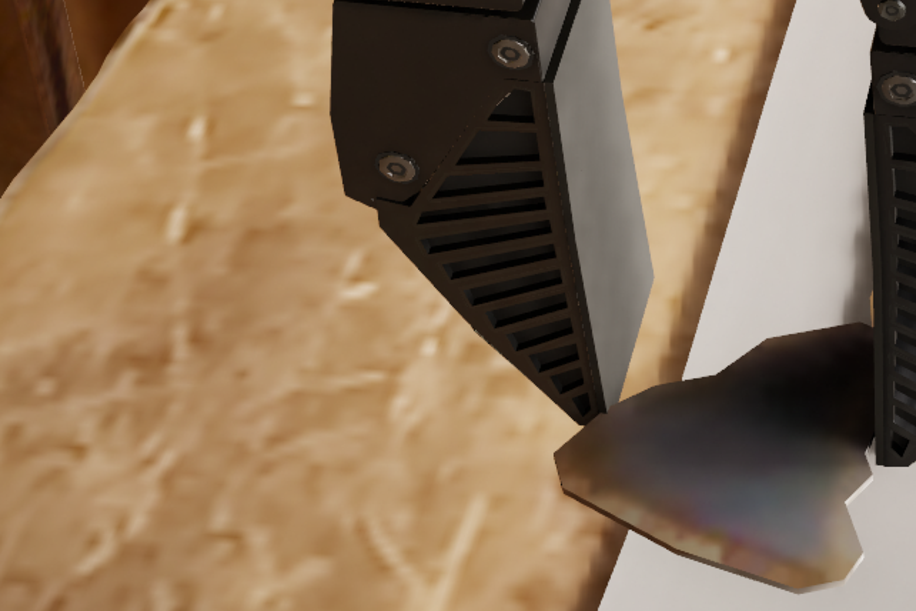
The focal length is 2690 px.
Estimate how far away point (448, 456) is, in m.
0.41
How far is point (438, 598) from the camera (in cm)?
39.2
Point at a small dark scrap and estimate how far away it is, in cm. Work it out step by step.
Position in the image: (722, 477)
Endpoints: (578, 502), (868, 451)
Size in the image = sqrt((868 - 578)**2 + (502 - 451)**2) = 294 px
Real size ~ 3.8 cm
Depth = focal length * real size / size in the image = 2690 * 3.8 / 294 = 34.8 cm
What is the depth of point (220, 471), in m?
0.42
